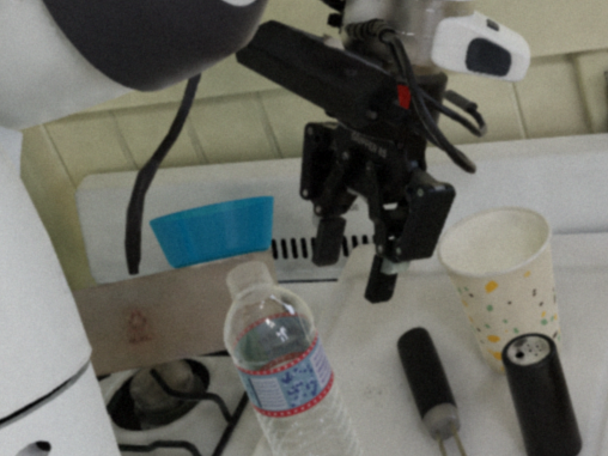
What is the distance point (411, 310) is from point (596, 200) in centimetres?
19.0

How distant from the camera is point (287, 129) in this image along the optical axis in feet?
4.07

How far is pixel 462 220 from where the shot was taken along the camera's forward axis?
97.1cm

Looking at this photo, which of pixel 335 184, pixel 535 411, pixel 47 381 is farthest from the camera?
pixel 335 184

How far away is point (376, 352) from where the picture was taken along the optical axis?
1.05 m

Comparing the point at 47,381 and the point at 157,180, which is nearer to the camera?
the point at 47,381

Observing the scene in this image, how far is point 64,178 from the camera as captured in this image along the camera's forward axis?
136.8cm

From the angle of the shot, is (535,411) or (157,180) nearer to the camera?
(535,411)

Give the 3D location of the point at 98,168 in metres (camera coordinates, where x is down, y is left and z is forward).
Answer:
(-0.063, 0.218, 1.344)

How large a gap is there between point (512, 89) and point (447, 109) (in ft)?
1.41

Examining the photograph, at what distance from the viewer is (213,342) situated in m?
1.07

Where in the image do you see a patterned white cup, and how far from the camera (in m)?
(517,255), 0.986 m

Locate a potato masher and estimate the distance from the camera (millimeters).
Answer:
[432, 406], 930 millimeters

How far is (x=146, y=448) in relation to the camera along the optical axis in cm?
107.1

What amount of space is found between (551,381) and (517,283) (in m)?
0.09

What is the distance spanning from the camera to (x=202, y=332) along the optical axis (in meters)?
1.07

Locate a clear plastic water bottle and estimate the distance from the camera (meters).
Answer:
(278, 365), 0.843 meters

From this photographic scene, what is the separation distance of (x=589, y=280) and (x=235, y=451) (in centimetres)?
33.0

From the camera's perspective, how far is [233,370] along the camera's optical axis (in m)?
1.20

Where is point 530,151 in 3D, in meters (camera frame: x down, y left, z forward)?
(-0.068, -0.202, 1.119)
